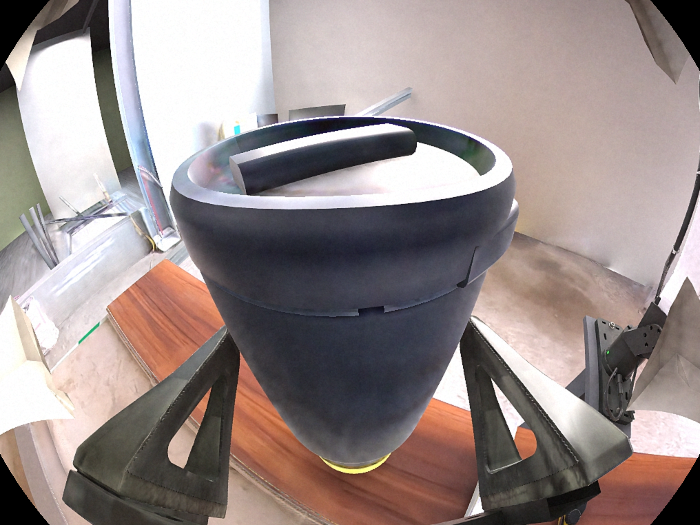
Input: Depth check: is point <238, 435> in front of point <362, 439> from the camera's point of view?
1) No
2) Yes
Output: 1) No
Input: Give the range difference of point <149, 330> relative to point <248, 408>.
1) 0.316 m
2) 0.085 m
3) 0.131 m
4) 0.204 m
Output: 2) 0.085 m
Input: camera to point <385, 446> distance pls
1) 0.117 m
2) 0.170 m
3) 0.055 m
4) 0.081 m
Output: 1) 0.117 m
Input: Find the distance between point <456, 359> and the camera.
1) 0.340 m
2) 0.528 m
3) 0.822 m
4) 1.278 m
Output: 4) 1.278 m
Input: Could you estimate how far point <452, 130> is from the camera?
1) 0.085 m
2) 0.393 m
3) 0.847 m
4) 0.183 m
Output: 1) 0.085 m
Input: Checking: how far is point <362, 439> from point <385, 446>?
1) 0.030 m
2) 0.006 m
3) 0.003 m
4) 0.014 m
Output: 1) 0.030 m
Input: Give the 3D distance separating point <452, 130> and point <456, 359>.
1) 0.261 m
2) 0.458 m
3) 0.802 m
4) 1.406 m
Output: 4) 1.406 m
